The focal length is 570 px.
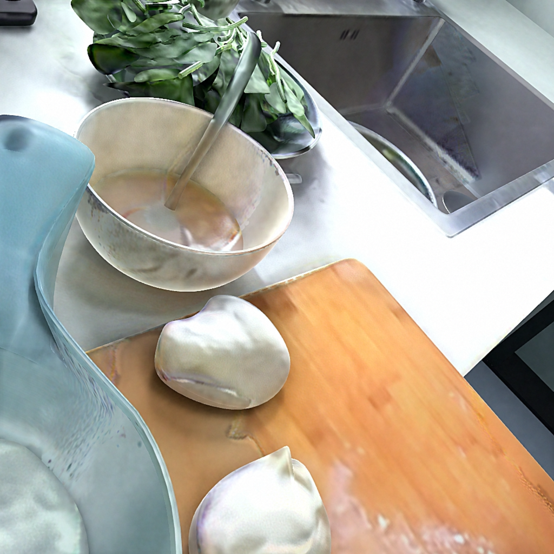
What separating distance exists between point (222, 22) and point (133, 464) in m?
0.469

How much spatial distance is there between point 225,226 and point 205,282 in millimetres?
77

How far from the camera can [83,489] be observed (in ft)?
0.672

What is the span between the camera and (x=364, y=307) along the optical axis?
39.9cm

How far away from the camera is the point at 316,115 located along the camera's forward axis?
0.533m

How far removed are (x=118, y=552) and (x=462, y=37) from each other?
1.080 metres

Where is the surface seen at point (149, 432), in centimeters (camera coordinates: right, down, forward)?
(-4.2, 5.0, 18.3)

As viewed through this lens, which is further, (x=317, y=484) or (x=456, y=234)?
(x=456, y=234)

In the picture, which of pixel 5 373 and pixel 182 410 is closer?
pixel 5 373

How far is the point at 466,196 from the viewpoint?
108.2 centimetres

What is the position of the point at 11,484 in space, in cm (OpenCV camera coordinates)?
(-9.6, 7.5, 20.4)

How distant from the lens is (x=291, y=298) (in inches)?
14.70

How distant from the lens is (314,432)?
312 mm

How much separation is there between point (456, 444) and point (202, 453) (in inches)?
6.57

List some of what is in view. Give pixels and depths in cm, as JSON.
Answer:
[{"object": "long spoon", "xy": [234, 93], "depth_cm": 38.8}, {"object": "spinach", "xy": [108, 65], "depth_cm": 42.1}]

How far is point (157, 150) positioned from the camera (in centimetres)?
39.2

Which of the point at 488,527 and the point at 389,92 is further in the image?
the point at 389,92

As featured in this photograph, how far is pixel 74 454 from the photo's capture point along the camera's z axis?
0.206m
